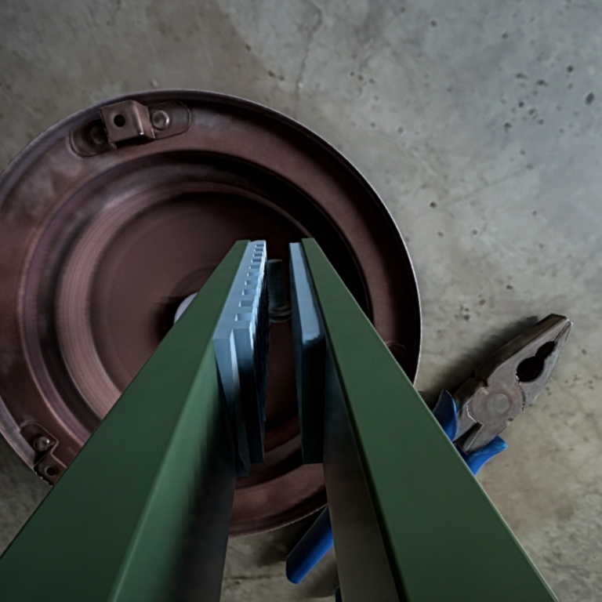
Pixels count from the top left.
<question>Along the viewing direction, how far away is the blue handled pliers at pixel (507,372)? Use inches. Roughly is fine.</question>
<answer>6in</answer>
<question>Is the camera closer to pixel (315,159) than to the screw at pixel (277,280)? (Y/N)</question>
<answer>N</answer>
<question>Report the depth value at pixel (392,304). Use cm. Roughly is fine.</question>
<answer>13cm</answer>
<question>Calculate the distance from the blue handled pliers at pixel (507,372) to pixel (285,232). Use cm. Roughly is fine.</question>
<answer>14cm</answer>
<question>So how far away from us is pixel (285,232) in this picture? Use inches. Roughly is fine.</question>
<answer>6in</answer>
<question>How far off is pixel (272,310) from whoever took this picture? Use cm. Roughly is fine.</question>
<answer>8cm</answer>
